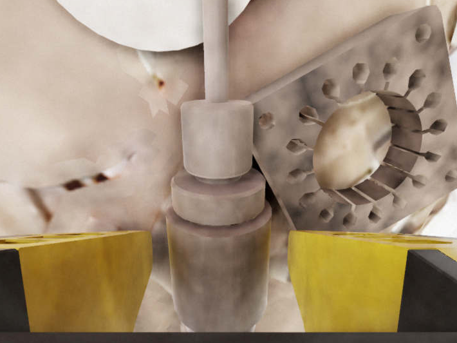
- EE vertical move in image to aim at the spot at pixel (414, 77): Up
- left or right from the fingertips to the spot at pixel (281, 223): Right
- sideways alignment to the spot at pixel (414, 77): 7 centimeters right
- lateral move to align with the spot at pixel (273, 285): 2 centimeters right
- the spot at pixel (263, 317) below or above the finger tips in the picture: Below
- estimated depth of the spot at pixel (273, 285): 12 centimeters
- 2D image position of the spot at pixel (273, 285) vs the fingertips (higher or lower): Lower
